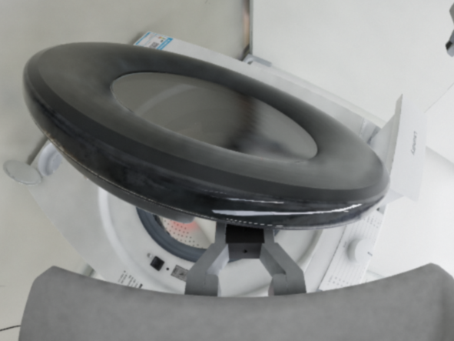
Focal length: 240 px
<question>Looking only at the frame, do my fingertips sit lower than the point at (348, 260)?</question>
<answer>No</answer>
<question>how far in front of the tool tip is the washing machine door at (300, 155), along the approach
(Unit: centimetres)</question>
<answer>13.0 centimetres</answer>
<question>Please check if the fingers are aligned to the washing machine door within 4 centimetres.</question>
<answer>No</answer>
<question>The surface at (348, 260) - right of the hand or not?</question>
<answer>Yes</answer>
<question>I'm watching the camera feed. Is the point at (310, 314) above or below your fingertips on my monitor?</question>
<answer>Below</answer>
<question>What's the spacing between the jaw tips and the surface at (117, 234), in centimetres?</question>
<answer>40.5 centimetres</answer>
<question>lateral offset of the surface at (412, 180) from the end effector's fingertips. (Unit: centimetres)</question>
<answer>Right: 29.4 centimetres</answer>
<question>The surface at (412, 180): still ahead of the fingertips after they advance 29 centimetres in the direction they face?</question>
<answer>No</answer>
